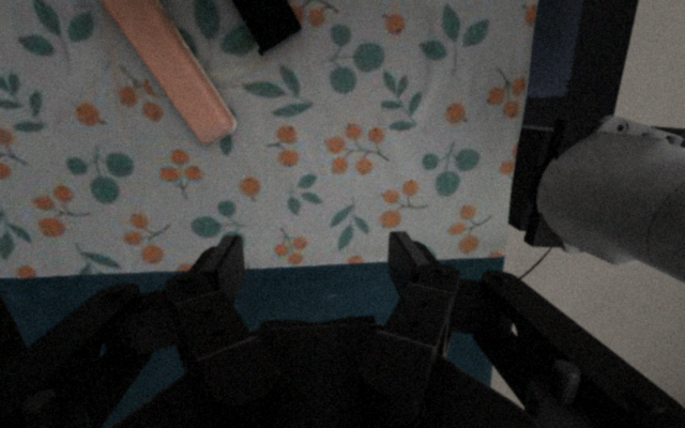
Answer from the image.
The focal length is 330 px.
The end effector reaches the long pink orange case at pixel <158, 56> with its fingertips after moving 0.161 meters to the left, 0.116 meters up and 0.250 meters forward.
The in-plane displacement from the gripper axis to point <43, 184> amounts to 0.330 meters to the left and 0.024 meters down.
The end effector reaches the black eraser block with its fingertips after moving 0.035 meters to the left, 0.145 meters up and 0.243 meters forward.
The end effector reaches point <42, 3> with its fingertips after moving 0.278 meters to the left, 0.167 meters up and 0.272 meters forward.
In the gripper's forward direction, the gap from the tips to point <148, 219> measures 0.274 meters.
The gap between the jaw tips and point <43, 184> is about 0.430 meters.
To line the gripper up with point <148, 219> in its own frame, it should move 0.217 meters to the left and 0.073 meters down.
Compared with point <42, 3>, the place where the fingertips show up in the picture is lower.
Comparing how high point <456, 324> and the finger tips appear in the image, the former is lower.
